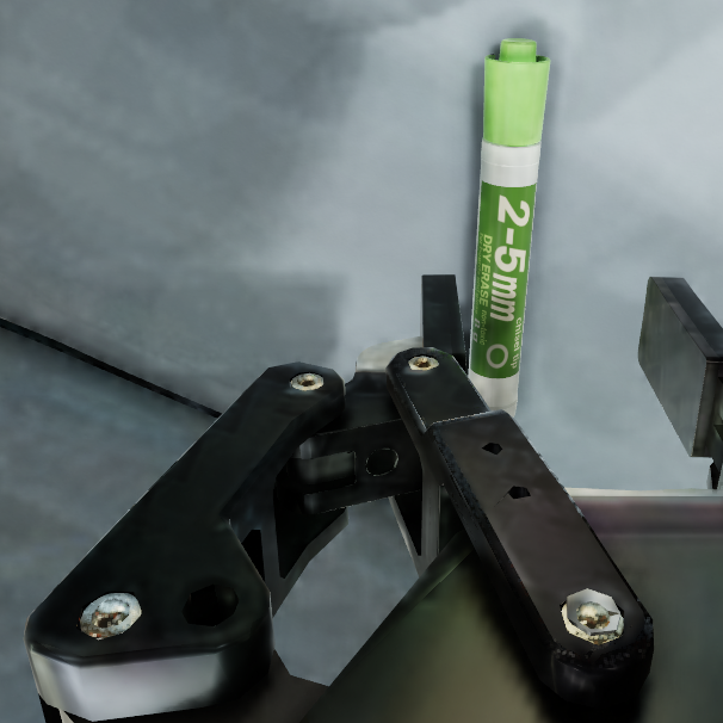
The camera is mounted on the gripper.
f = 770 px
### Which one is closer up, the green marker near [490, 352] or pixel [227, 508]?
pixel [227, 508]

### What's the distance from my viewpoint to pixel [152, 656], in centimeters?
7.9 cm

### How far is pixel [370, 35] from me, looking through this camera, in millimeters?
206 mm

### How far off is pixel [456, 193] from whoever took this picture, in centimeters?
22.7 cm

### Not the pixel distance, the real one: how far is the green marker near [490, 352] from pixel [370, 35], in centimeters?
10.0 cm

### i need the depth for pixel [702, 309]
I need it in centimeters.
14.6 cm

